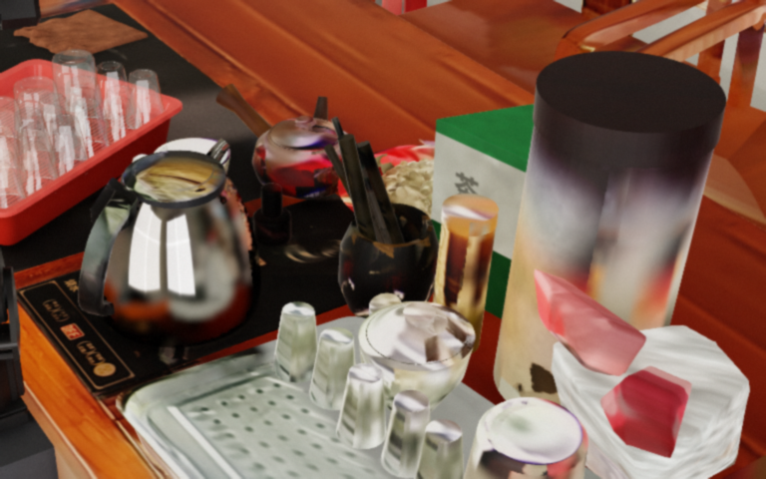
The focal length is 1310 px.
Does the red snack pack at (608, 354) fit in 8.7 centimeters of space side to side? yes
From where this photo was taken, how far away is the red snack pack at (608, 354), in cm? approximately 100.3 centimeters
